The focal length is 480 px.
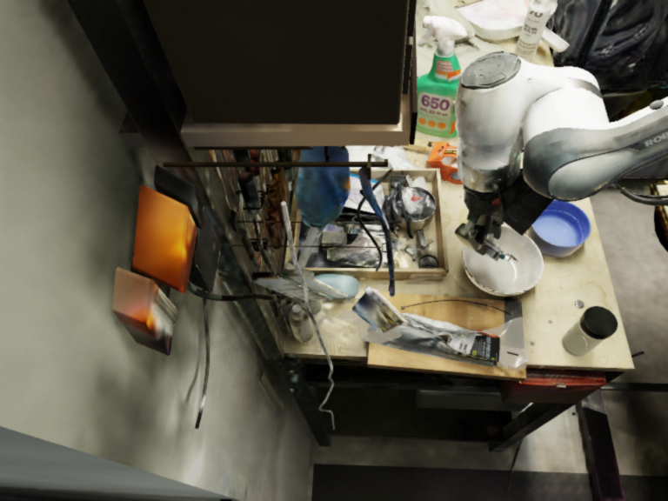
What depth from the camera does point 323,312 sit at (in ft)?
2.914

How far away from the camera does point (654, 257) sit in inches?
75.21

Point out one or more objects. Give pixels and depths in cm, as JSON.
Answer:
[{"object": "plastic package", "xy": [470, 342], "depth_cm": 78.7}]

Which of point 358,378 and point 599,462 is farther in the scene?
point 599,462

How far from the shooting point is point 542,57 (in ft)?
3.964

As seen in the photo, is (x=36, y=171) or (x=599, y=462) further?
(x=599, y=462)

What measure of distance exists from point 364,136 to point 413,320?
1.598ft

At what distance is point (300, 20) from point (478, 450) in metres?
1.628

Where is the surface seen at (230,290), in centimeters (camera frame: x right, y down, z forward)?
(-13.2, 5.2, 61.5)

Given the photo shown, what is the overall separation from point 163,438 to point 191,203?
245 millimetres

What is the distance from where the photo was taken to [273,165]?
39.8 centimetres

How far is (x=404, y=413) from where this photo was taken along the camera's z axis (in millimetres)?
1495

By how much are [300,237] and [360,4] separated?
2.278 ft

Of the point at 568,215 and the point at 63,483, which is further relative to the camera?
the point at 568,215

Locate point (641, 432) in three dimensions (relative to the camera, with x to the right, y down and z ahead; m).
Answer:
(1.019, 0.604, 1.599)

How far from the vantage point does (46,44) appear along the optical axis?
299mm

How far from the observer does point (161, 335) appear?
39.9 cm

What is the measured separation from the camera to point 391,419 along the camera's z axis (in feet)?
4.883
